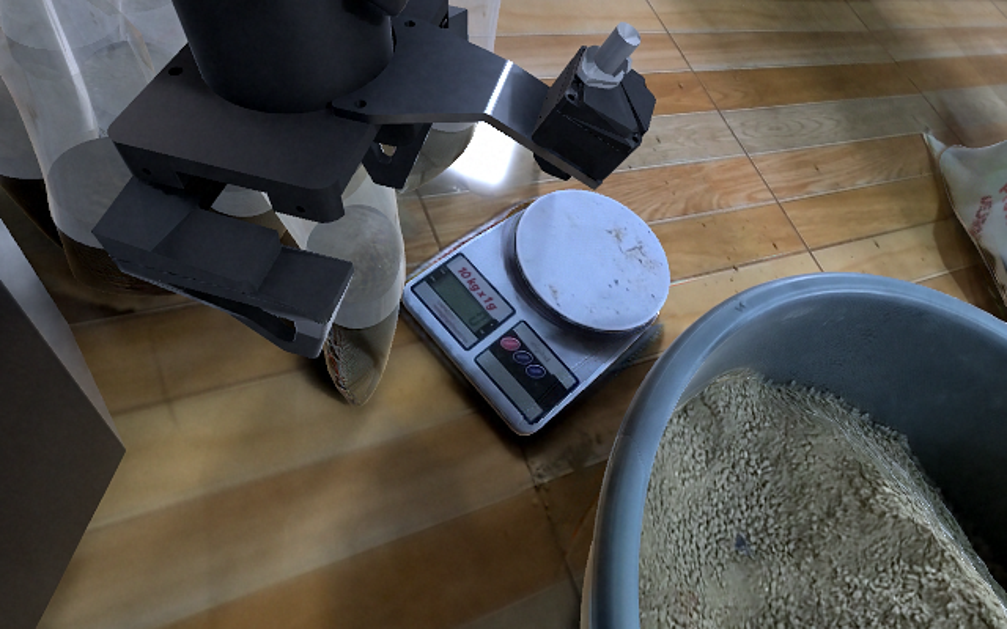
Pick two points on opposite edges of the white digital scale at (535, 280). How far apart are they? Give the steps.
Real size ≈ 14.6 cm
Edges: (492, 227), (610, 363)
Size in pixels = √((610 − 492)² + (363 − 227)²) = 180 px
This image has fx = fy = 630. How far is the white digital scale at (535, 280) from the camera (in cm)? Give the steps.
Depth = focal length × real size ÷ size in pixels = 630 × 14.6 ÷ 180 = 51.1 cm
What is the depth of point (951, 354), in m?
0.434
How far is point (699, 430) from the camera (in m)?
0.432
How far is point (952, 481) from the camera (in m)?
0.480
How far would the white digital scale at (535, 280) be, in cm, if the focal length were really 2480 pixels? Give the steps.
Depth = focal length × real size ÷ size in pixels = 2480 × 14.6 ÷ 180 = 201.2 cm
